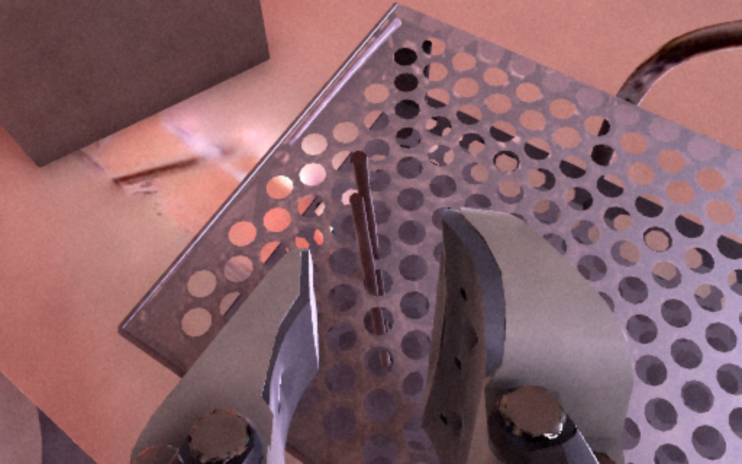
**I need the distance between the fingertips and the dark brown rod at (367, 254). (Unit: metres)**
0.022 m.

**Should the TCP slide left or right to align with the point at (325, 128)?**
Left.

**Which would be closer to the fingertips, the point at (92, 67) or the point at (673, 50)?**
The point at (673, 50).

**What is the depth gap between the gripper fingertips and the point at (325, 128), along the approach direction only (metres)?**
0.072 m.

